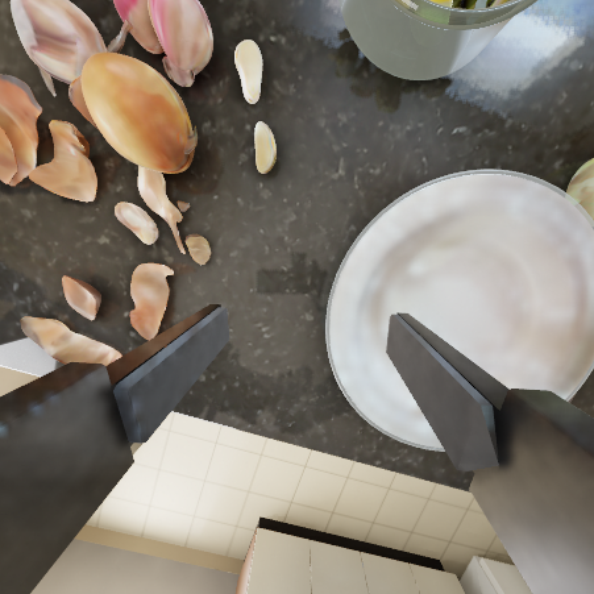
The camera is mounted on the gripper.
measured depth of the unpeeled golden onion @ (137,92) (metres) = 0.11
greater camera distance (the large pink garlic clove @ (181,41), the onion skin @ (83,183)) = onion skin
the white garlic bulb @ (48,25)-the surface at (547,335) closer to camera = white garlic bulb @ (48,25)
